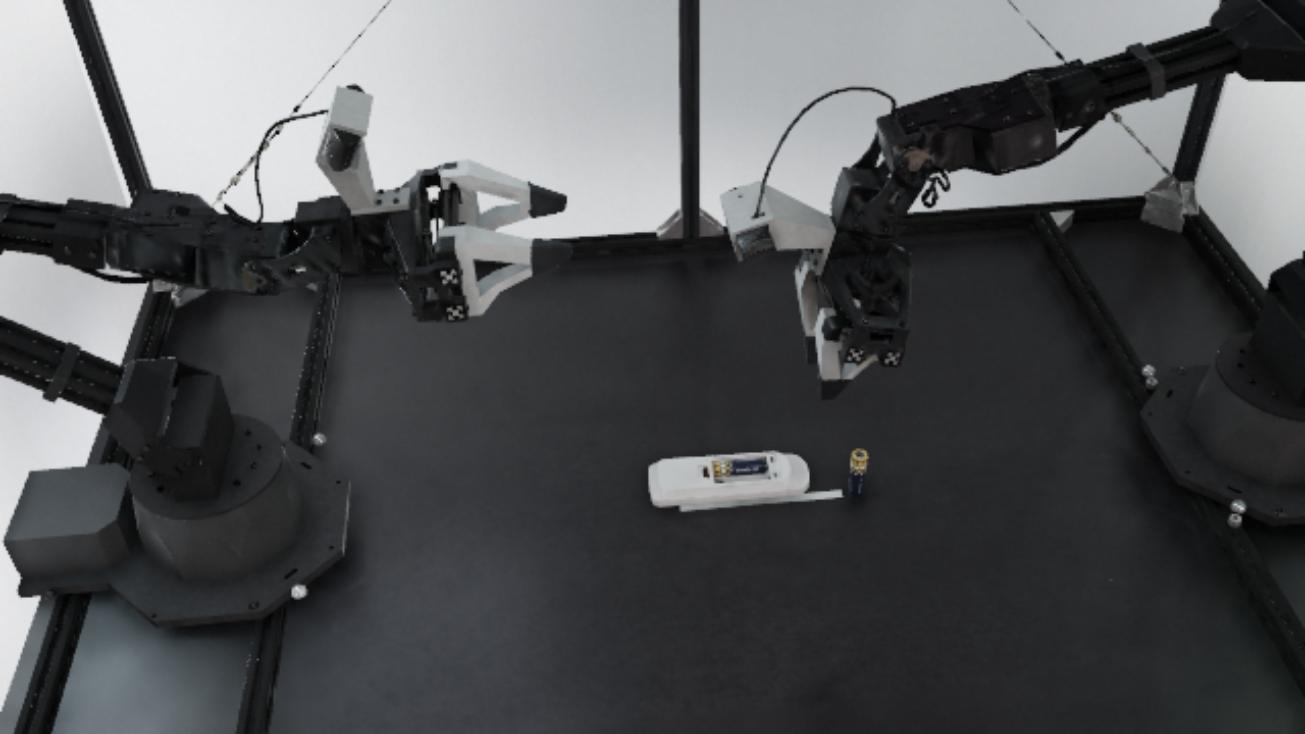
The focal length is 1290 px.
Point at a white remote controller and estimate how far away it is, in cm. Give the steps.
Location: (673, 484)
Endpoints: (648, 484), (809, 471)
Apparent span = √((809 - 648)² + (484 - 471)²) = 162 px
Real span ≈ 14.8 cm
Distance = focal length · real span / apparent span = 1290 · 14.8 / 162 = 117.9 cm
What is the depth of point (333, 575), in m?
1.119
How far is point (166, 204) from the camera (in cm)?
93.8
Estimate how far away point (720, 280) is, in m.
1.441
